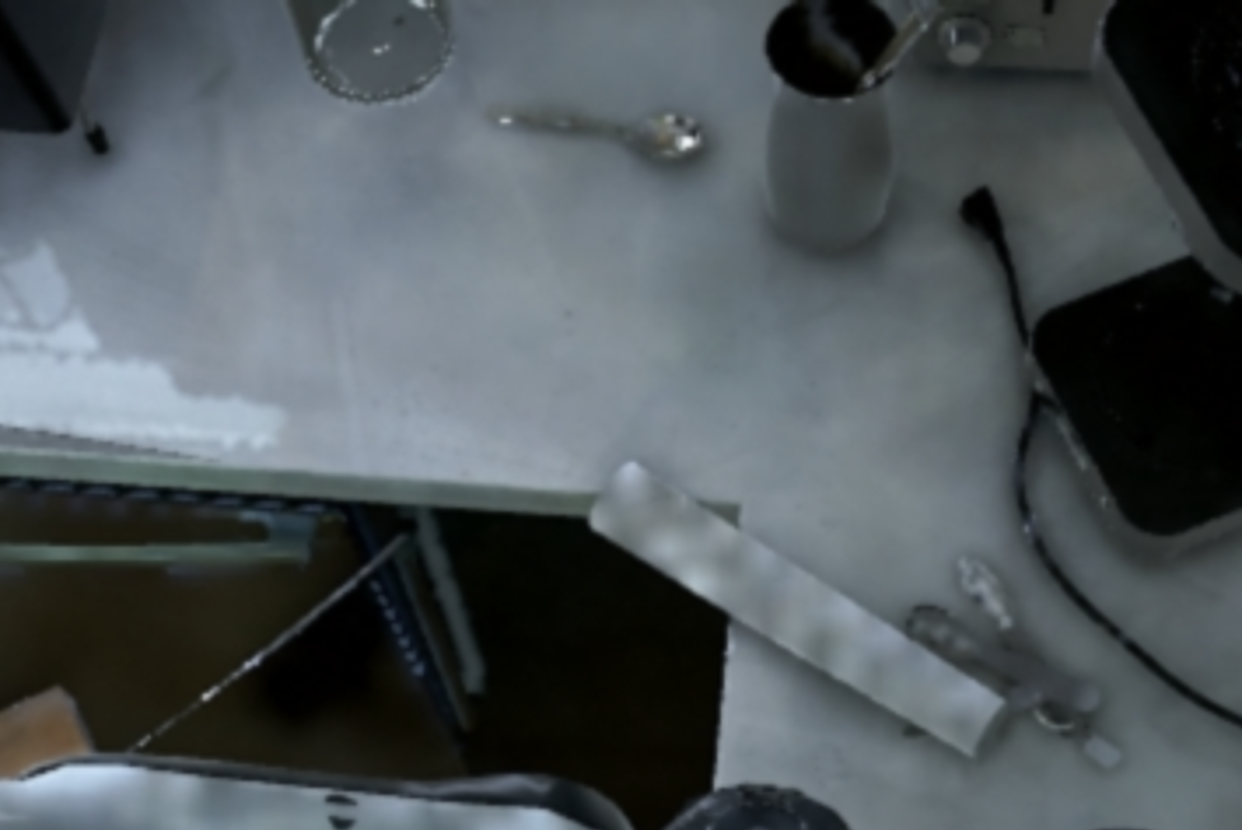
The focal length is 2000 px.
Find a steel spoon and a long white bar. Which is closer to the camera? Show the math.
Steel spoon: at (655, 134), depth: about 136.3 cm
Long white bar: at (911, 684), depth: about 116.8 cm
Compare the depths: 116.8 < 136.3
Closer to the camera: long white bar
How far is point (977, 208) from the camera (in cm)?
132.7
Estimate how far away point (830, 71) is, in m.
1.28
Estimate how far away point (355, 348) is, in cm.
130.2
